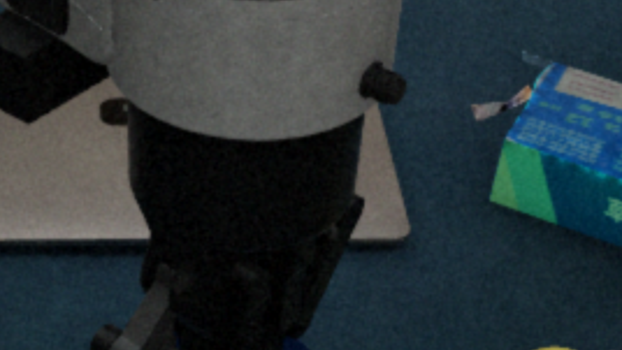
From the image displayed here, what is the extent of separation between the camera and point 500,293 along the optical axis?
69.5cm

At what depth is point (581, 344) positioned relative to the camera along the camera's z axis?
2.197 feet

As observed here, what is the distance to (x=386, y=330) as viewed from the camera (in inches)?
26.15

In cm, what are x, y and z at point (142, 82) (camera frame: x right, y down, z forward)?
(-4.8, -2.6, 37.6)

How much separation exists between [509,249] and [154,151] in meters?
0.364

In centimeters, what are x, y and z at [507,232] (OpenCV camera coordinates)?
(10.8, 3.2, 73.6)

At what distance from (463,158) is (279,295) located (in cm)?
34.5

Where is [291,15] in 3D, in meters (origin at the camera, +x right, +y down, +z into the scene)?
(-0.005, -0.042, 0.352)

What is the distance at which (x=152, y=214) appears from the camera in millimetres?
414

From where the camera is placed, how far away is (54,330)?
641 millimetres

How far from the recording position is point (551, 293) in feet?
2.293

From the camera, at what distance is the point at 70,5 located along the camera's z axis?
395 millimetres

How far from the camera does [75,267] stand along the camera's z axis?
2.231ft

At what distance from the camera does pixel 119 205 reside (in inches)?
27.84
